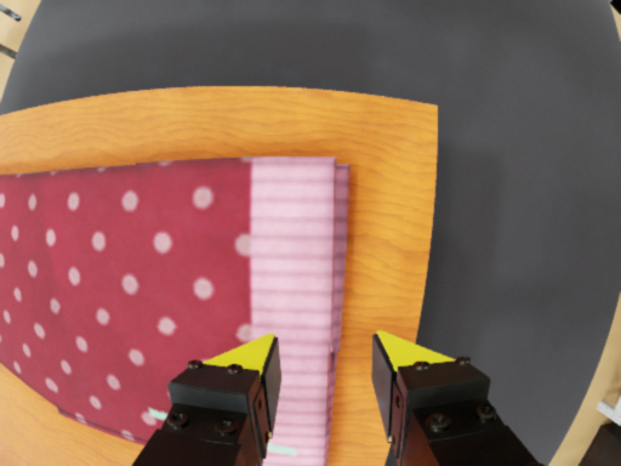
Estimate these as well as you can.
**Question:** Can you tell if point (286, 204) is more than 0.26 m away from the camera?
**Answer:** No

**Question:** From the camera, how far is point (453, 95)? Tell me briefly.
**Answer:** Its depth is about 0.194 m.

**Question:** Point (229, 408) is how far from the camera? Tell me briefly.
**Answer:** The depth is 0.061 m.

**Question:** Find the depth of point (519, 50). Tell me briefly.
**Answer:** It's 0.189 m away.

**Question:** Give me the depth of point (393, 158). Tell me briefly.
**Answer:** I'd estimate 0.122 m.

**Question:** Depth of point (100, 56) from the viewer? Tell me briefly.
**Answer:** 0.198 m, roughly.

